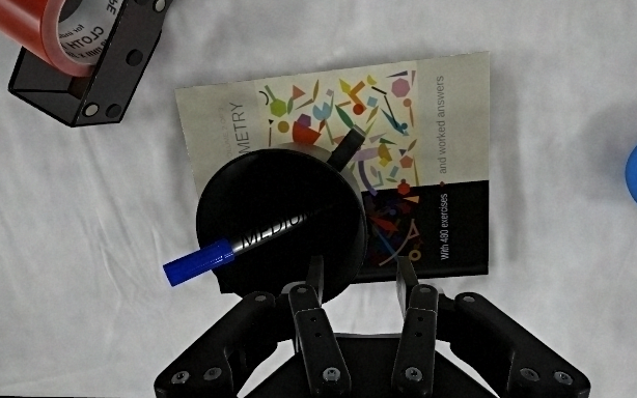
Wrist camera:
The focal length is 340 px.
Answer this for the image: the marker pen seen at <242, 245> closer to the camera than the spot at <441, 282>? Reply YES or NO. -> YES
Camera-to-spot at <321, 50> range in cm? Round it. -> Roughly 32 cm.
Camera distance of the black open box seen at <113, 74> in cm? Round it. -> That's 31 cm.
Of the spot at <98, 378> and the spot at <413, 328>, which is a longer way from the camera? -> It would be the spot at <98, 378>.
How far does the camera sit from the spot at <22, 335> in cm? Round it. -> Its depth is about 45 cm.
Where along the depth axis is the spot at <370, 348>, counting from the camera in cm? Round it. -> Roughly 12 cm from the viewpoint.
